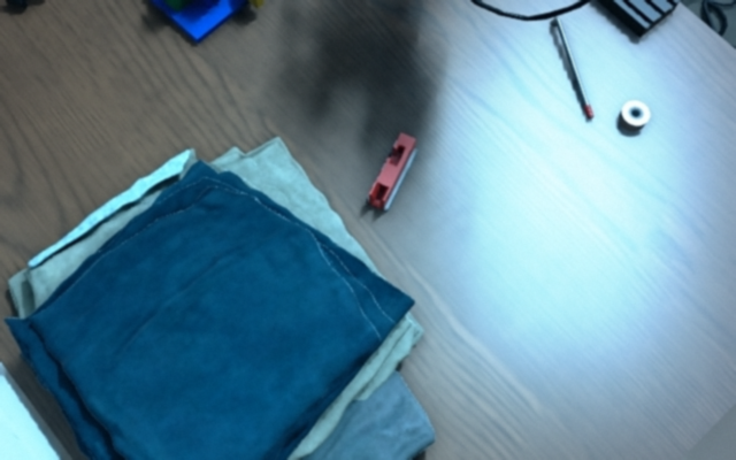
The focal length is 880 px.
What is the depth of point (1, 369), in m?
0.81
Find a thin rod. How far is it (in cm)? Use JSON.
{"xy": [557, 23], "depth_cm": 99.0}
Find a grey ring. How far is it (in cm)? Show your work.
Position in the image: (628, 117)
Edge pixels: (625, 128), (642, 103)
Apparent size = √((642 − 625)² + (128 − 103)²) = 30 px
Physical size ≈ 3.3 cm
Depth = focal length × physical size ÷ apparent size = 880 × 3.3 ÷ 30 = 96.8 cm
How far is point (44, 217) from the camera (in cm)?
89.3
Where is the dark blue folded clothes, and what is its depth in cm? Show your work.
Position in the image: (217, 298)
Edge pixels: (95, 251), (311, 428)
Apparent size = √((311 − 95)² + (428 − 251)²) = 279 px
Physical size ≈ 25.5 cm
Depth = focal length × physical size ÷ apparent size = 880 × 25.5 ÷ 279 = 80.4 cm
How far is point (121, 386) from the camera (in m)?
0.72
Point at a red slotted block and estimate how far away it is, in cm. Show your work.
Position in the image: (401, 156)
Edge pixels: (375, 208), (411, 136)
Apparent size = √((411 − 375)² + (208 − 136)²) = 80 px
Physical size ≈ 8.4 cm
Depth = focal length × physical size ÷ apparent size = 880 × 8.4 ÷ 80 = 92.4 cm
